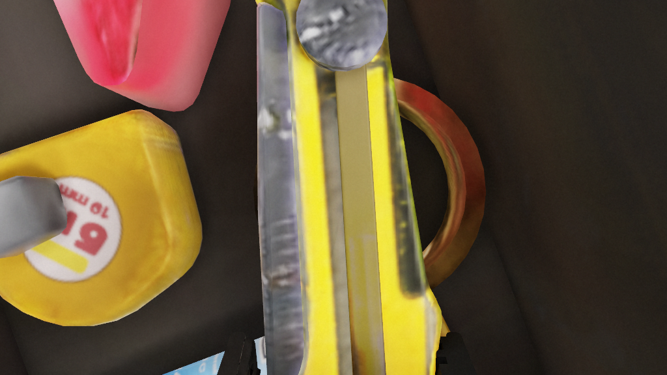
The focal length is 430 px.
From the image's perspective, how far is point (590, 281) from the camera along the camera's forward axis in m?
0.117

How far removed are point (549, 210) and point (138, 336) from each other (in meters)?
0.162

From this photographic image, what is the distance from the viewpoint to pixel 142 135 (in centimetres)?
14.5

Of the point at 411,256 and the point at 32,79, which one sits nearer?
the point at 411,256

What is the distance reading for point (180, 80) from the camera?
0.157m

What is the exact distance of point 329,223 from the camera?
0.102 m

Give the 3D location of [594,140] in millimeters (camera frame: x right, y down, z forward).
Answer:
(57, -10, 95)

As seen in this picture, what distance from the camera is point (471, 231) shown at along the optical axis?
0.154m

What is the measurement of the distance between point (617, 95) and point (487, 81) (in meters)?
0.053

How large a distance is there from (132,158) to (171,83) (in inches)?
1.17

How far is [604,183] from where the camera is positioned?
0.097 m

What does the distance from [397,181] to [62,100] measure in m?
0.152

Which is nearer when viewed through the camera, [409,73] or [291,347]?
[291,347]

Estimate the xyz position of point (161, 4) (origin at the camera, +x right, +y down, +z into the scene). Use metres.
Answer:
(-0.050, -0.054, 0.127)

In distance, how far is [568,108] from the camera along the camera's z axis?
0.328 ft

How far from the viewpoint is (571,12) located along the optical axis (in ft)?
0.288

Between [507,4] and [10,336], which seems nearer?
[507,4]
